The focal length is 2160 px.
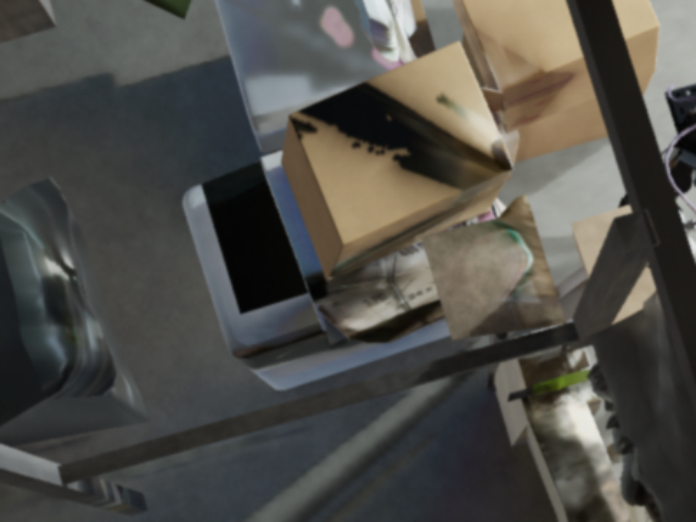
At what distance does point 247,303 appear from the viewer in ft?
16.065

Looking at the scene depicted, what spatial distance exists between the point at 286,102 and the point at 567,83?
649 mm

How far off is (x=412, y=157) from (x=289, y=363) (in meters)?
1.083

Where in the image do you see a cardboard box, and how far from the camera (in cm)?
(383,142), 431.3 cm

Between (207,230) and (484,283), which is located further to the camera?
(207,230)

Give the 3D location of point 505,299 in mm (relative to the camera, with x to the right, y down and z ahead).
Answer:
(318, 77, 4378)

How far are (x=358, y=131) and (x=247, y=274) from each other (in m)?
0.703

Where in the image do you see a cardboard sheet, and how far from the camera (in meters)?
(504, 274), 4.387 meters

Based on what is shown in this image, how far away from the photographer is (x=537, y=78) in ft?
15.765

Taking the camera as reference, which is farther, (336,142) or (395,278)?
(395,278)

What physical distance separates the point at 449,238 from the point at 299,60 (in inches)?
27.18

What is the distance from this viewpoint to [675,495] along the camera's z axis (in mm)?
4002

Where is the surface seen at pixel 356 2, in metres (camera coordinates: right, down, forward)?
(0.019, -0.552, 4.597)

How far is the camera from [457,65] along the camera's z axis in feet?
14.309

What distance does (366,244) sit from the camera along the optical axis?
438.1cm

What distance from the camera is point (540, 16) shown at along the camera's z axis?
4.811m

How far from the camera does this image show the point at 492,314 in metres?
4.373

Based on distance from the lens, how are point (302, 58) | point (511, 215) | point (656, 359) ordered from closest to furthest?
point (656, 359)
point (511, 215)
point (302, 58)

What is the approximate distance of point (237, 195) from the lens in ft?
16.177
